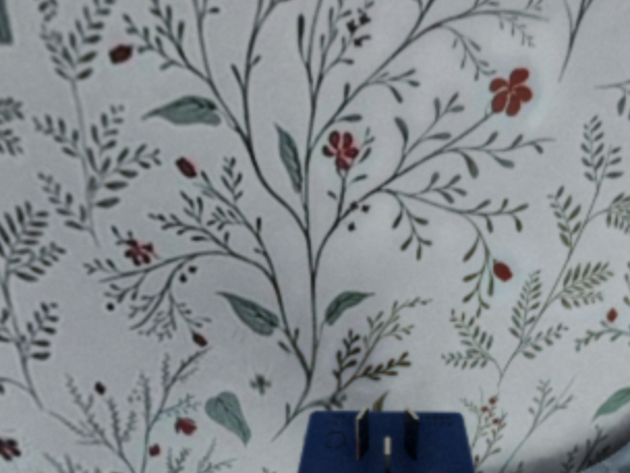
Check the photo: how much farther is the spot at pixel 591,471 than the spot at pixel 430,434?
Close to 0.053 metres.
Can you estimate how far the spot at pixel 378,467 is from the spot at pixel 604,467?
Approximately 0.148 metres.
i need the depth for the spot at pixel 378,467
I'd say 0.141 metres.
ok so the spot at pixel 604,467 and the spot at pixel 396,420, which one is further away from the camera in this shot
That would be the spot at pixel 604,467.
